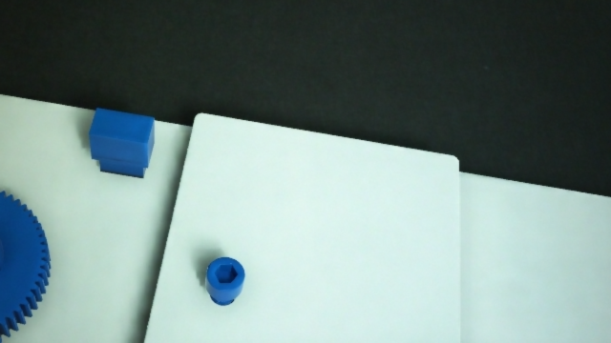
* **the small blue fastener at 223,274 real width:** 1.3 centimetres
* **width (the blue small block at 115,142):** 2.3 centimetres
